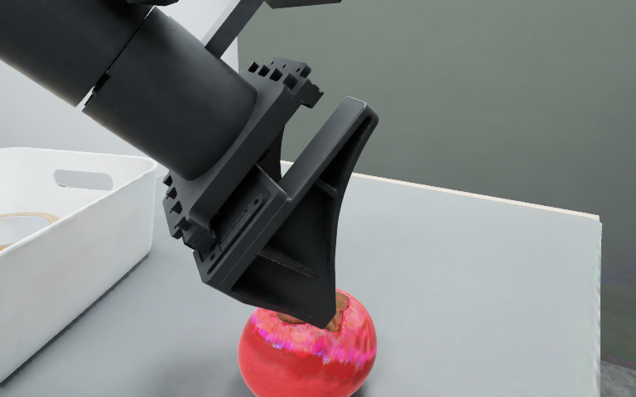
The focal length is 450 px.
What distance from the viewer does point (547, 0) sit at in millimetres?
1249

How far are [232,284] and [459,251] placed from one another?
354 millimetres

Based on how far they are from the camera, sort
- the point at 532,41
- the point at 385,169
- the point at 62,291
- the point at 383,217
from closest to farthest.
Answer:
1. the point at 62,291
2. the point at 383,217
3. the point at 532,41
4. the point at 385,169

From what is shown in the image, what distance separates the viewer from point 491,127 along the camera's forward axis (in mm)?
1418

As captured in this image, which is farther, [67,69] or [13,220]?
[13,220]

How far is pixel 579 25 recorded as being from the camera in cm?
123.1

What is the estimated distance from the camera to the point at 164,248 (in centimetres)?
47.5

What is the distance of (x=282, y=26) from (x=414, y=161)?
0.700 m

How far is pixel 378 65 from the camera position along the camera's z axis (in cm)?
153.1

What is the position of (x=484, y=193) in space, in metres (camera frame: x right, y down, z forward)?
(0.557, -0.015, 1.488)

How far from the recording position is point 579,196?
4.450 feet

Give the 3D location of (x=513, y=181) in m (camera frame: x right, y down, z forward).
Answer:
(0.628, -0.055, 1.435)

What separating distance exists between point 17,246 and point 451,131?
1386mm

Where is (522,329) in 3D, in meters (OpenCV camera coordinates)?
(0.162, 0.104, 0.354)

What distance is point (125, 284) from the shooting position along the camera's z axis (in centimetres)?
40.5

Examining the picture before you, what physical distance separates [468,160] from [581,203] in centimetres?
35.8

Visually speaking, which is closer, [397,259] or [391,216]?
[397,259]

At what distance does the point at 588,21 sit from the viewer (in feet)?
4.001

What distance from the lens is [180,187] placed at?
21.6 cm

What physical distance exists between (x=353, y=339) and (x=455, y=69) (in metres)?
1.329

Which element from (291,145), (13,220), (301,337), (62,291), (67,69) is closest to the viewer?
(67,69)

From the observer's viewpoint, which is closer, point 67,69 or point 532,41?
point 67,69

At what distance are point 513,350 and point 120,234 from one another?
332mm
